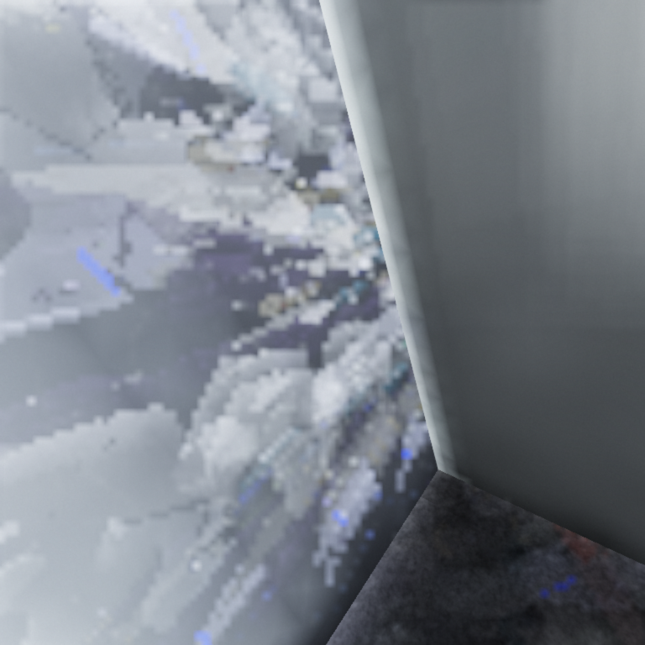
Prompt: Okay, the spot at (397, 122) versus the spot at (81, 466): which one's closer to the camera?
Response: The spot at (81, 466).

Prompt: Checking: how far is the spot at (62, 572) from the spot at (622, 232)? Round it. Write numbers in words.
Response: Ninety-nine centimetres.

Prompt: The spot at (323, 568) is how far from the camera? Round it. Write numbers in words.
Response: Ninety-two centimetres.

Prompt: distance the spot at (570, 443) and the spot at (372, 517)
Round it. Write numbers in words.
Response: Fifty-seven centimetres.

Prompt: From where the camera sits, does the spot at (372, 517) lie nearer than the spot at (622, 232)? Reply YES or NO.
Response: NO.

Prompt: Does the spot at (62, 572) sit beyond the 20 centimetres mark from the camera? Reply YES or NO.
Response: YES.

